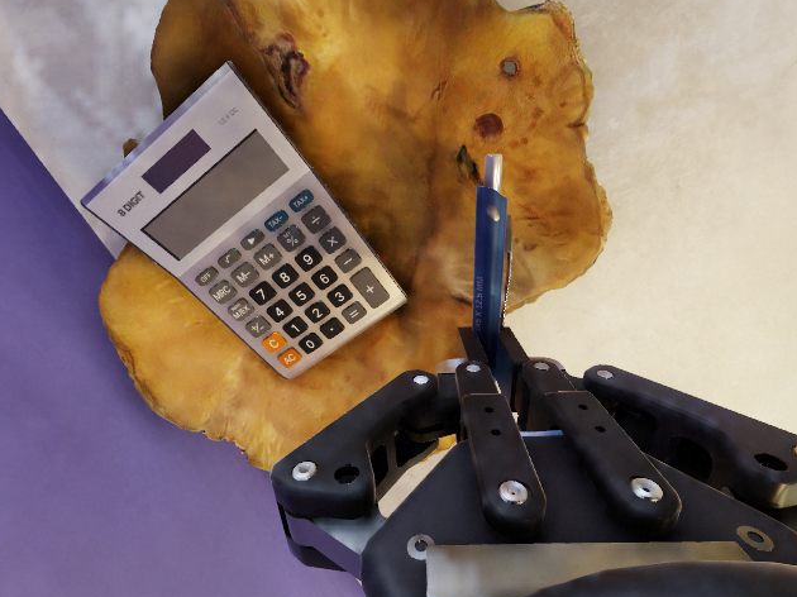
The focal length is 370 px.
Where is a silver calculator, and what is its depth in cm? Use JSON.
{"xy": [191, 192], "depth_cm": 18.6}
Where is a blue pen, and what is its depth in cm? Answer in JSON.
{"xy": [491, 232], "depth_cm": 13.6}
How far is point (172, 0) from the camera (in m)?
0.154
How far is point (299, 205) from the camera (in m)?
0.197
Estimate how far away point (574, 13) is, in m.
0.187
